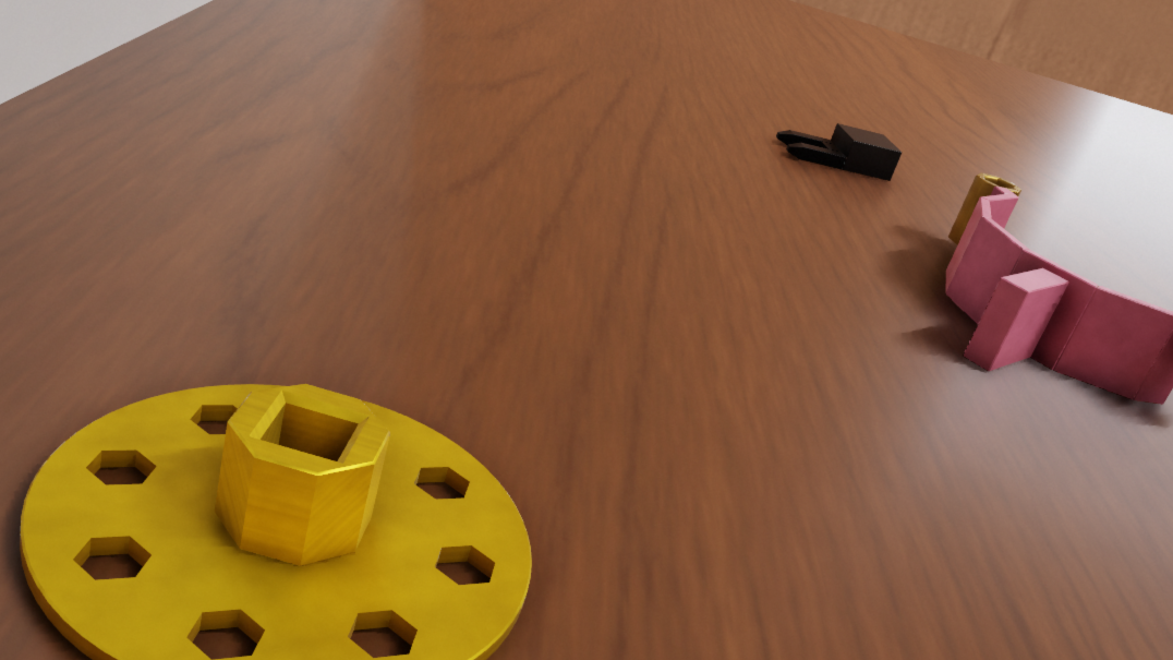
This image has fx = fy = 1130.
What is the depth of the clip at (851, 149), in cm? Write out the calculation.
Real size ≈ 4.6 cm
Edges: (777, 132), (898, 160)
Size in pixels = √((898 − 777)² + (160 − 132)²) = 124 px
Depth = focal length × real size ÷ size in pixels = 1130 × 4.6 ÷ 124 = 41.9 cm
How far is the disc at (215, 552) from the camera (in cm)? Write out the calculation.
Real size ≈ 6.7 cm
Edges: (20, 552), (530, 552)
Size in pixels = 530 − 20 = 510 px
Depth = focal length × real size ÷ size in pixels = 1130 × 6.7 ÷ 510 = 14.8 cm
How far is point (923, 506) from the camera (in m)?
0.217
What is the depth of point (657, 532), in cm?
18.6
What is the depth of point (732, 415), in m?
0.228
